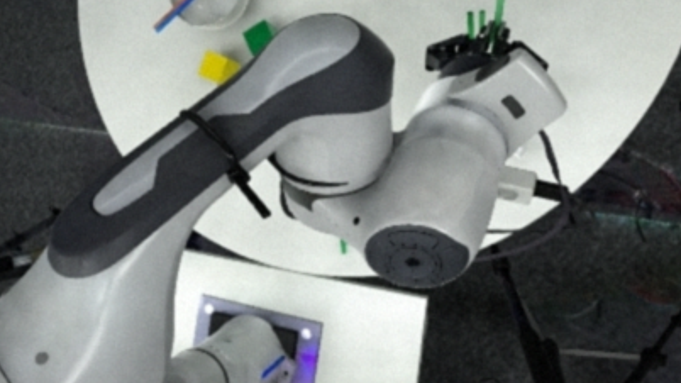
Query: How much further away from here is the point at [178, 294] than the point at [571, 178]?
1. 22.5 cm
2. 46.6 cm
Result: 1. 22.5 cm
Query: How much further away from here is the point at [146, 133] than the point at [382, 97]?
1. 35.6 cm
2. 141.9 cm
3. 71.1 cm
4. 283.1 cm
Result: 3. 71.1 cm
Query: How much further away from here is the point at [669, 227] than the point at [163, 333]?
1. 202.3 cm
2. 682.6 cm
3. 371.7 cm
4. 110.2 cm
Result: 4. 110.2 cm
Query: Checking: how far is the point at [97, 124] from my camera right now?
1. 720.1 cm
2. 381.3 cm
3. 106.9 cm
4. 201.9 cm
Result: 4. 201.9 cm
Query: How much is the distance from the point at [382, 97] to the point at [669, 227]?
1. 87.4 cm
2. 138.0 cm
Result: 2. 138.0 cm
